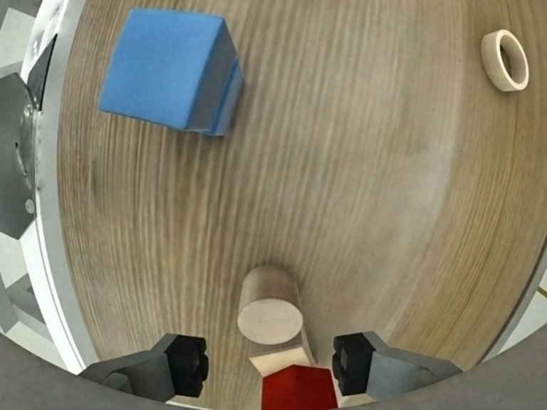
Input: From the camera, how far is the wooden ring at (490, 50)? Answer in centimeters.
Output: 8.2 cm.
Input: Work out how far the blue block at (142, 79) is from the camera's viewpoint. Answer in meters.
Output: 0.046 m.
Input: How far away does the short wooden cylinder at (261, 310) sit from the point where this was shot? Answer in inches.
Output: 3.8 in.
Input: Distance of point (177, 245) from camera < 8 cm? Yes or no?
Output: No.
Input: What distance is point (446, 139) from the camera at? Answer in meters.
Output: 0.106 m.
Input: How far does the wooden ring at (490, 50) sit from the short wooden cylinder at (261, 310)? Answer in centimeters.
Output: 19.2 cm.
